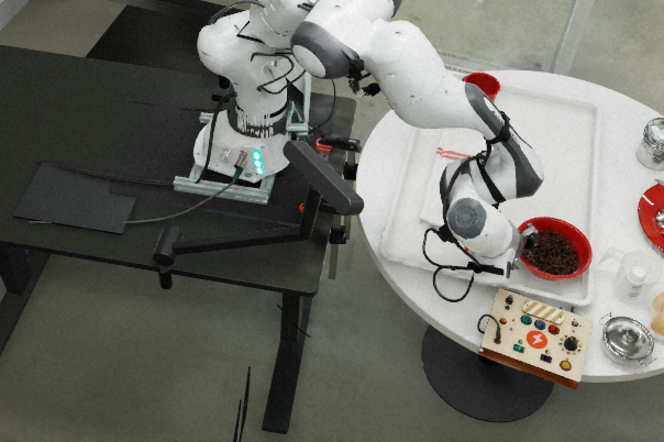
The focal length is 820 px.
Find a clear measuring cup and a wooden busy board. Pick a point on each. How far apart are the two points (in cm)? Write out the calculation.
Clear measuring cup: at (654, 275), depth ≈ 167.9 cm
Wooden busy board: at (554, 338), depth ≈ 159.8 cm
Difference in the image plane ≈ 25.5 cm
Depth difference = 167.9 - 159.8 = 8.1 cm
Straight-line distance = √(difference in the image plane² + depth difference²) = √(25.5² + 8.1²) = 26.8 cm
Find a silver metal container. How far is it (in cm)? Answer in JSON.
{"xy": [655, 158], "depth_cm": 193.5}
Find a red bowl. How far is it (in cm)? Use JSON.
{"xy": [564, 229], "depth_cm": 176.2}
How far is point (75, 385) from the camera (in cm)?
230.4
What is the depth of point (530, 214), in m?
1.841
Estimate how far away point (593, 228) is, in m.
1.791
